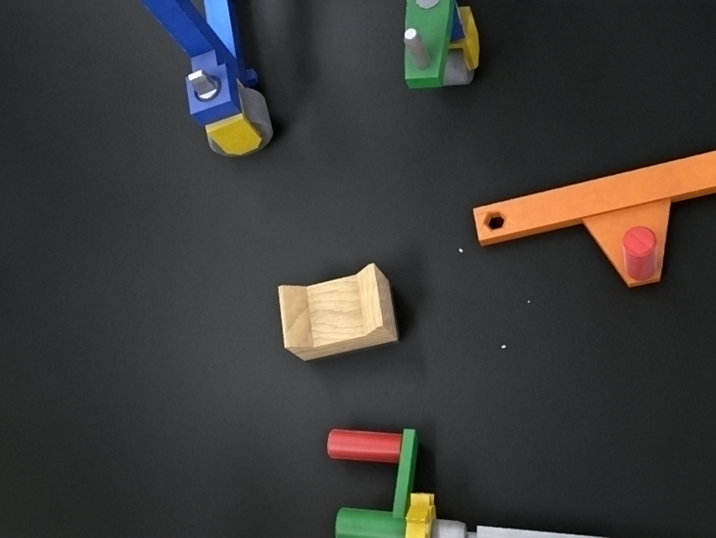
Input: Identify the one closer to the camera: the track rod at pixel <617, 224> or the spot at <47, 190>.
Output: The track rod at pixel <617, 224>.
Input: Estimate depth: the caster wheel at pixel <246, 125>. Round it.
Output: 0.55 meters.
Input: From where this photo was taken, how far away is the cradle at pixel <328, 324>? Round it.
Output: 0.50 meters.
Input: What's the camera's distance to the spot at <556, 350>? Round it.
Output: 0.49 meters.
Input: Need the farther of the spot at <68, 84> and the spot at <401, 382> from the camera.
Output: The spot at <68, 84>.
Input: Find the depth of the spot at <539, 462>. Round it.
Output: 0.47 meters.
